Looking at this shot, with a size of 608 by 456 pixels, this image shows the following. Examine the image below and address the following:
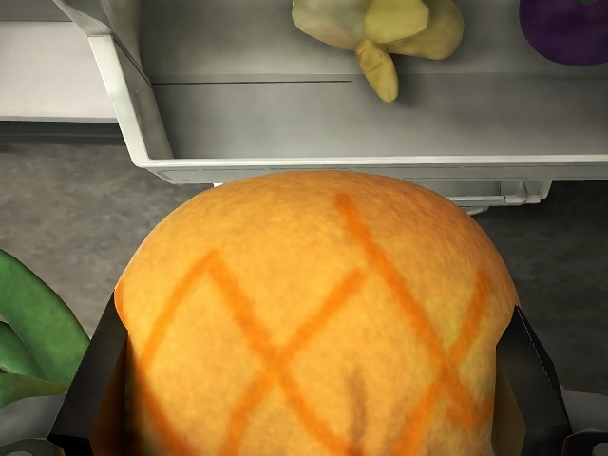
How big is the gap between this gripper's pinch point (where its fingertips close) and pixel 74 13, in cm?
30.0

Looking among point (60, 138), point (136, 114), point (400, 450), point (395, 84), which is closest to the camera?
point (400, 450)

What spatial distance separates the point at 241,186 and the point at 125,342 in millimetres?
34

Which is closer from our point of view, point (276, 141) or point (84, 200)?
point (276, 141)

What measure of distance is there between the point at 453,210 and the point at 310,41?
1.251 ft

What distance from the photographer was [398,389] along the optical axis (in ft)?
0.291

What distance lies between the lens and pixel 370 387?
0.089m

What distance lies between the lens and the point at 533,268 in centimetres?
131.6

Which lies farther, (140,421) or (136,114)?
(136,114)

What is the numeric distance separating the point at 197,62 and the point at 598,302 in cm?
114.8

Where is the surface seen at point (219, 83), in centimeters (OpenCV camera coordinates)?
(-6.5, -11.3, 46.7)

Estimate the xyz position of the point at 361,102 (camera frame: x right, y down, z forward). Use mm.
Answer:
(44, -97, 464)

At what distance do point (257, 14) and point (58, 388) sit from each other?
406mm

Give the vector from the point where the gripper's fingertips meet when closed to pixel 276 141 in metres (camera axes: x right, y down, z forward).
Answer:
(-0.022, -0.085, 0.338)

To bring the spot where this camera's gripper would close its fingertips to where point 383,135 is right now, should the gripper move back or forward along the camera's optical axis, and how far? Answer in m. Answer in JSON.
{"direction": "forward", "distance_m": 0.336}

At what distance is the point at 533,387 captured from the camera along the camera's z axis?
0.092 metres

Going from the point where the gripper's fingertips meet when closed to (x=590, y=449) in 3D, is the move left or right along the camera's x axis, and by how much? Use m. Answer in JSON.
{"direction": "right", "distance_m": 0.036}

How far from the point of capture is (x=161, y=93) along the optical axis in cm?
46.8

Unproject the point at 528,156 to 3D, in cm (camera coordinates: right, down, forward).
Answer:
(14.0, -4.5, 37.2)

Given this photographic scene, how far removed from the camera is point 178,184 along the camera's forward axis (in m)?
1.346

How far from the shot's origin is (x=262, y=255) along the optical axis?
97 millimetres

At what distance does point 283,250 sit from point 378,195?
2.1cm

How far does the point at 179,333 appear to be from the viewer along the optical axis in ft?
0.320

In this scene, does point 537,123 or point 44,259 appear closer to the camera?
point 537,123

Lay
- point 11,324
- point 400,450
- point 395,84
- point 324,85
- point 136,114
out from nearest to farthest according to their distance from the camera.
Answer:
1. point 400,450
2. point 11,324
3. point 136,114
4. point 395,84
5. point 324,85

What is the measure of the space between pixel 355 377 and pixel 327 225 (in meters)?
0.025

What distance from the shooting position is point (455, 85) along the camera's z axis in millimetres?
462
